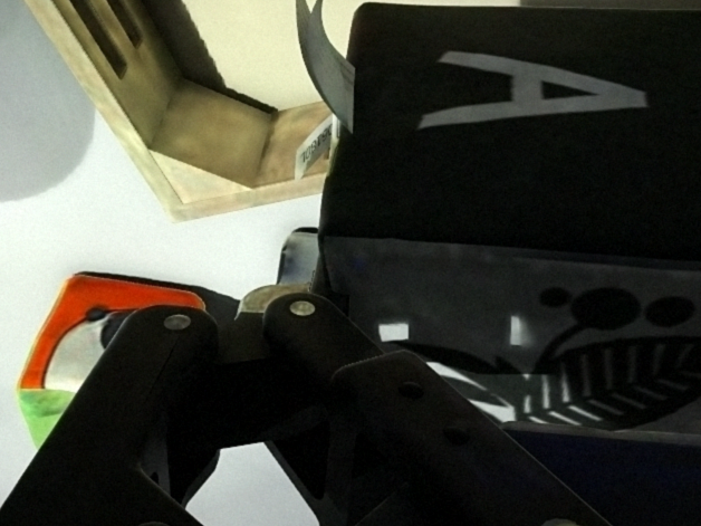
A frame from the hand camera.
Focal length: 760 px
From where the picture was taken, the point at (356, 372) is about 10 cm away.
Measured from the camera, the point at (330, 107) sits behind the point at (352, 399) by 4 cm.
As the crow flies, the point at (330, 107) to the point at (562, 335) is 6 cm.
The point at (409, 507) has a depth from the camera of 8 cm.
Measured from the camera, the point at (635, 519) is 8 cm away.
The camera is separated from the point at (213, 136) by 31 cm.
